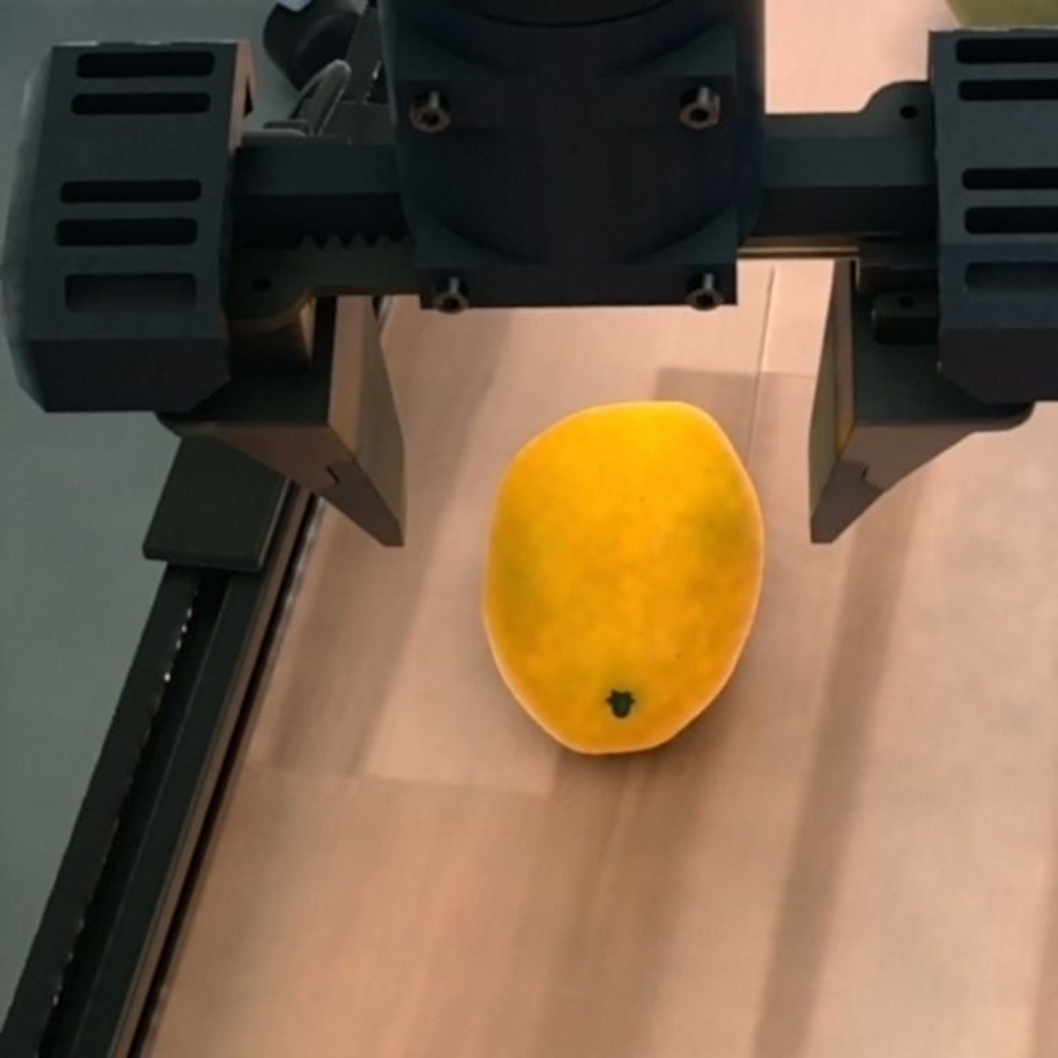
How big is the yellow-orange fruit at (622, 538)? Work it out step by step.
Real size ≈ 6.2 cm
Edges: (622, 403), (622, 751)
Size in pixels = 751 - 403 = 348 px
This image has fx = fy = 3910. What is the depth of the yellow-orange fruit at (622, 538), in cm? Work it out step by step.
Depth = focal length × real size / size in pixels = 3910 × 6.2 / 348 = 69.7 cm
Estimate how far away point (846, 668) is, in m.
0.707
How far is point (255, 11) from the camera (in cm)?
222.2
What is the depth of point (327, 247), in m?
0.609
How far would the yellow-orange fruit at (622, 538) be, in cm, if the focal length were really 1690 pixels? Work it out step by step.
Depth = focal length × real size / size in pixels = 1690 × 6.2 / 348 = 30.1 cm
